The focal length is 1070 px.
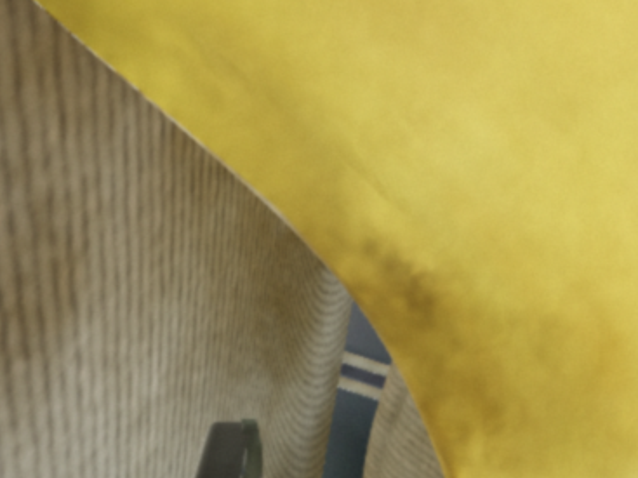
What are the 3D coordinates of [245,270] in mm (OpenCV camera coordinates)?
(-19, 8, 283)

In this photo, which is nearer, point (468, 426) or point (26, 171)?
point (468, 426)

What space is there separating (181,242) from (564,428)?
10.9 centimetres

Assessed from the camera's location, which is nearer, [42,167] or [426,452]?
[42,167]

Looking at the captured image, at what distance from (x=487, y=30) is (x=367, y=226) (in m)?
0.02

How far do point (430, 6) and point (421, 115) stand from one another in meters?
0.01

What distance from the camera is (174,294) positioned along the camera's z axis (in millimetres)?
231

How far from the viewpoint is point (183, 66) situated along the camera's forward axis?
100 millimetres

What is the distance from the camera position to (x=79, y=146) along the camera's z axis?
0.553ft

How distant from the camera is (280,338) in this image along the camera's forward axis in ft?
1.18

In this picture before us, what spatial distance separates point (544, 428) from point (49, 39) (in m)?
0.09

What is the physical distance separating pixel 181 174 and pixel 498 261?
0.348 ft

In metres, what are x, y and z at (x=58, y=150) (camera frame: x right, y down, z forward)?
(-0.038, -0.013, 0.163)

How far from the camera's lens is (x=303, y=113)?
0.10 meters

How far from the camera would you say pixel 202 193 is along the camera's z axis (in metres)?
0.23

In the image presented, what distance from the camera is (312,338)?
43.4 cm

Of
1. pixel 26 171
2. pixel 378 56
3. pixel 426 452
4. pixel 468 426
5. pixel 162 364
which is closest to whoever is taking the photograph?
pixel 378 56

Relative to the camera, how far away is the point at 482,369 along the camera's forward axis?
0.13m

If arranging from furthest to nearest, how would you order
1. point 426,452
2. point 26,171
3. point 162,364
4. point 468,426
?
point 426,452 → point 162,364 → point 26,171 → point 468,426

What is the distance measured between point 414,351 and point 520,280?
0.01 meters

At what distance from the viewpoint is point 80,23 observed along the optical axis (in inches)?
3.81

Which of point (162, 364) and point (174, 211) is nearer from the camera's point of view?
point (174, 211)

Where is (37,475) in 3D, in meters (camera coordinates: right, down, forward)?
(-0.050, 0.042, 0.192)
